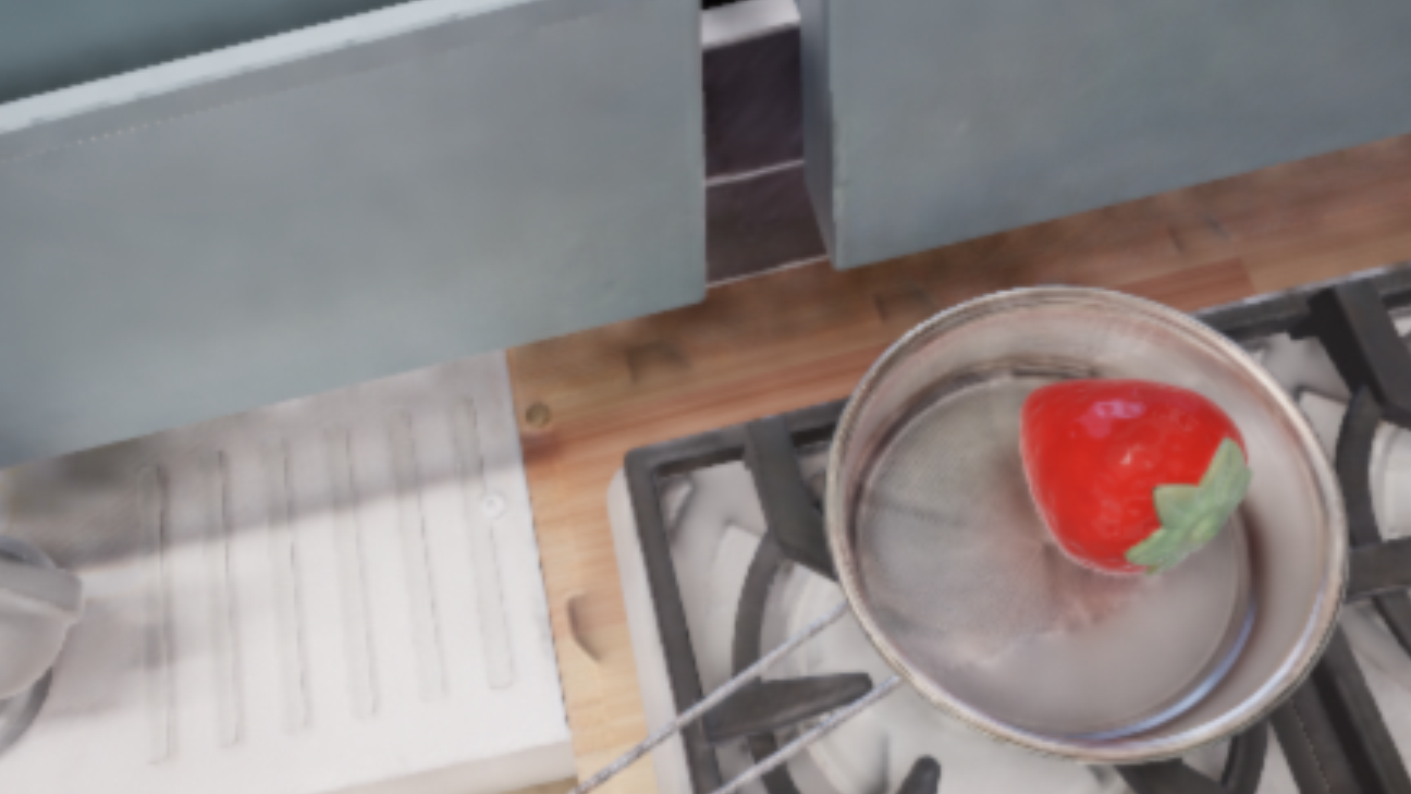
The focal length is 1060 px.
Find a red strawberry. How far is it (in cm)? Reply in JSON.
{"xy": [1190, 468], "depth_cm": 19.5}
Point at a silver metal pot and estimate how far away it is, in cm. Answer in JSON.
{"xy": [935, 468], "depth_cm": 24.2}
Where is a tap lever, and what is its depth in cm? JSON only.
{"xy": [8, 625], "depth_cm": 23.5}
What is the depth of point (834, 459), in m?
0.216
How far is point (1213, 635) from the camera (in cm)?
22.1
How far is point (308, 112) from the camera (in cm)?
15.4
